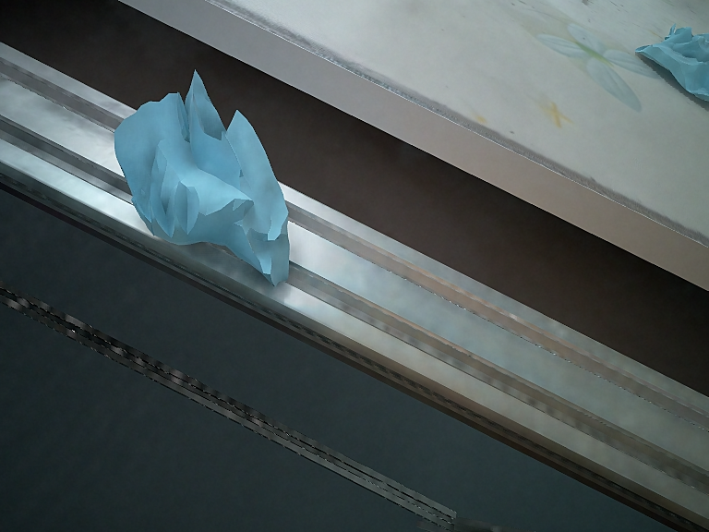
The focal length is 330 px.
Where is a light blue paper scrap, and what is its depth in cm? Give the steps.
Position in the image: (210, 180)
Endpoints: (148, 101), (269, 281)
Span in the image = √((269 - 148)² + (281 - 101)²) = 217 px
True span ≈ 8.5 cm
Distance from the camera = focal length · true span / span in the image = 330 · 8.5 / 217 = 12.9 cm
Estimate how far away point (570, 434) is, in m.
0.14
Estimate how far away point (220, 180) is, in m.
0.12
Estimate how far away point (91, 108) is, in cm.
16.9
